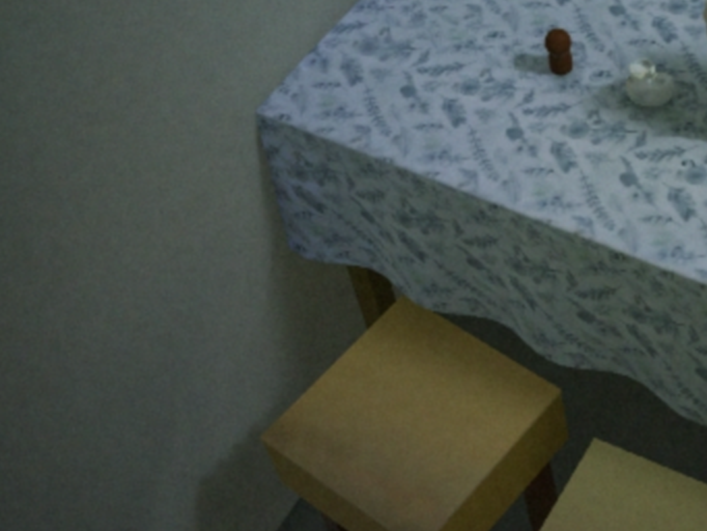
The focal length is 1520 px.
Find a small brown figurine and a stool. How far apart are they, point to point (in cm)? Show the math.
Small brown figurine: pixel (558, 65), depth ~ 199.3 cm
Stool: pixel (432, 434), depth ~ 201.9 cm
Gap in the image plane ~ 51.8 cm
Depth gap = 201.9 - 199.3 = 2.6 cm
Straight-line distance = sqrt(gap in the image plane**2 + depth gap**2) = sqrt(51.8**2 + 2.6**2) = 51.9 cm
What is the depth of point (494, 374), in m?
2.074
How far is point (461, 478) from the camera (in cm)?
197.1
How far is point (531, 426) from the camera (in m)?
2.024
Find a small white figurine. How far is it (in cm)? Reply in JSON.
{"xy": [639, 90], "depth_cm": 193.7}
